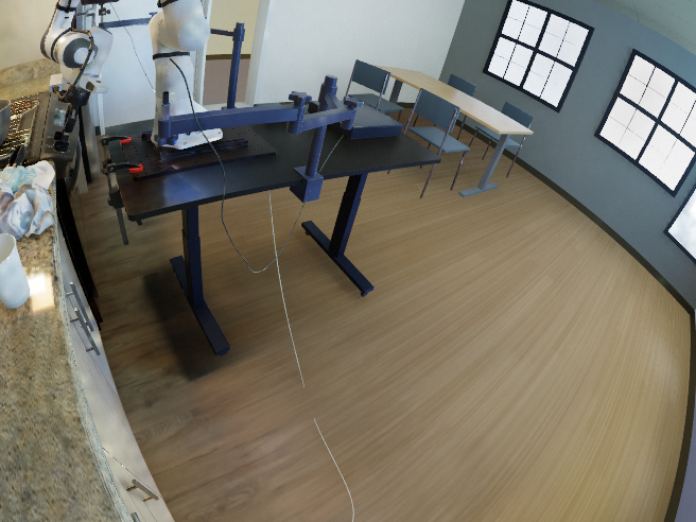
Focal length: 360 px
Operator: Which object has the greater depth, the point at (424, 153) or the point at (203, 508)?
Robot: the point at (424, 153)
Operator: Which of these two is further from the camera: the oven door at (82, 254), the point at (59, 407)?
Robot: the oven door at (82, 254)
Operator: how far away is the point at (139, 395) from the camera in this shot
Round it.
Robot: roughly 116 cm
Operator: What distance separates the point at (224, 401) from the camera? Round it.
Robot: roughly 126 cm
